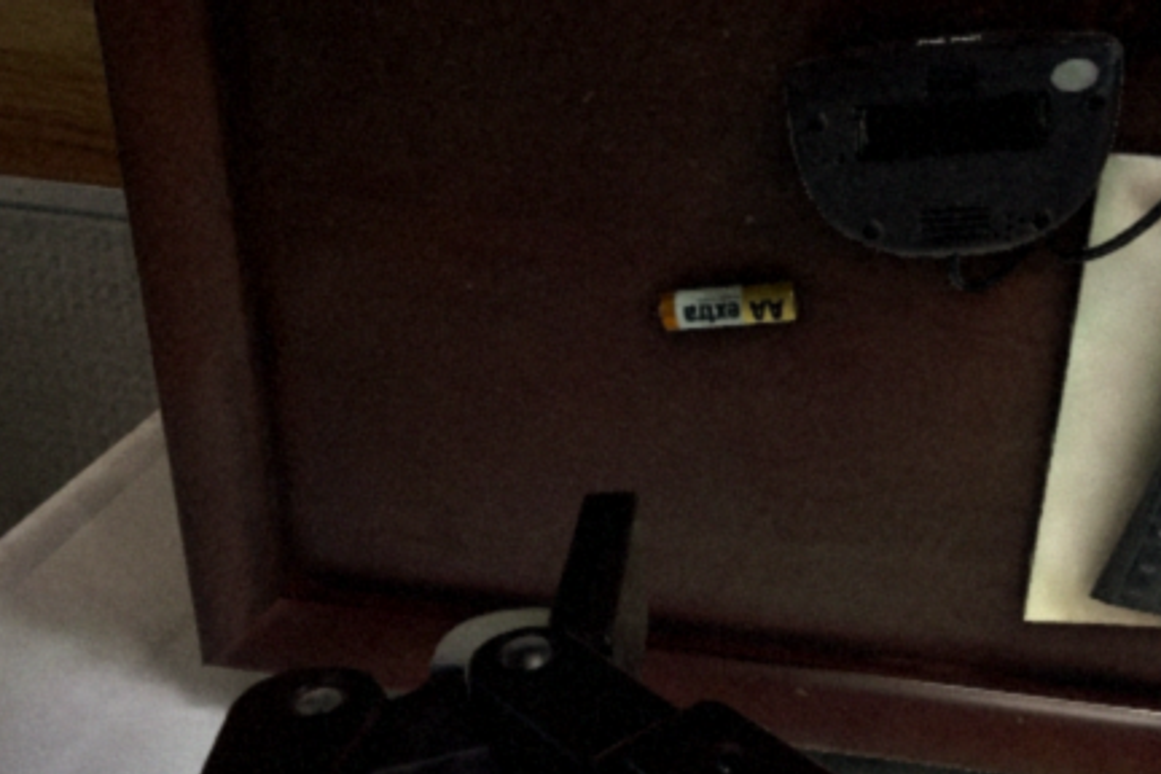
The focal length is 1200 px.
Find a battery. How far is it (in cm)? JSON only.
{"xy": [778, 296], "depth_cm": 43.2}
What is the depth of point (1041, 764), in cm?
50.6
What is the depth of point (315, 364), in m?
0.479
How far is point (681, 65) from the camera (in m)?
0.409
